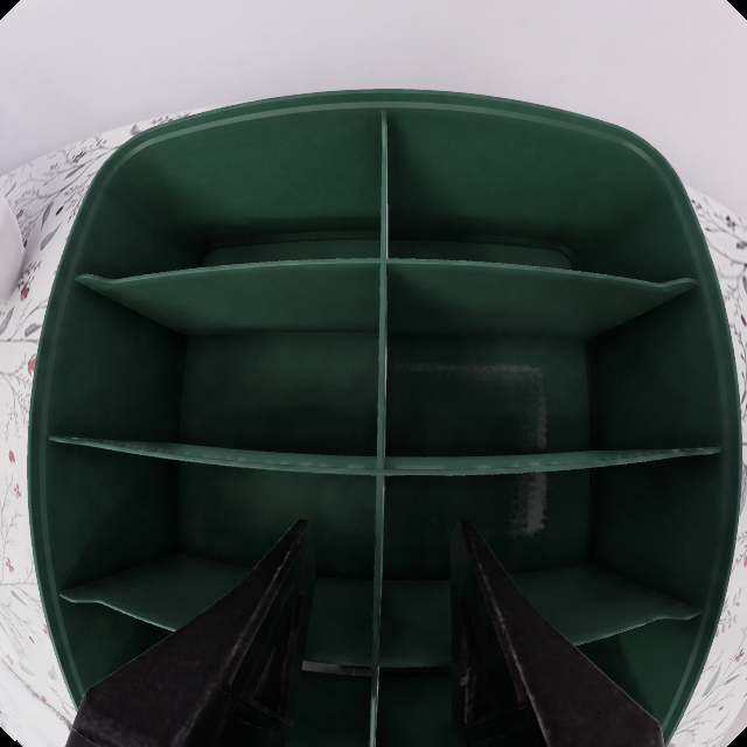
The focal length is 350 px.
Which horizontal and vertical shift centers the end effector on point (x=726, y=368), in m?
Answer: Needs 0.112 meters to the right and 0.054 meters up to point at point (x=726, y=368).
Which horizontal and vertical shift centers the end effector on point (x=531, y=195), in m?
Answer: Needs 0.063 meters to the right and 0.096 meters up to point at point (x=531, y=195).
Which horizontal and vertical shift centers the end effector on point (x=334, y=234), in m?
Answer: Needs 0.032 meters to the left and 0.071 meters up to point at point (x=334, y=234).
How far does the TCP still need to travel forward to reach the level of point (x=334, y=234), in m?
Answer: Looks like 0.122 meters.
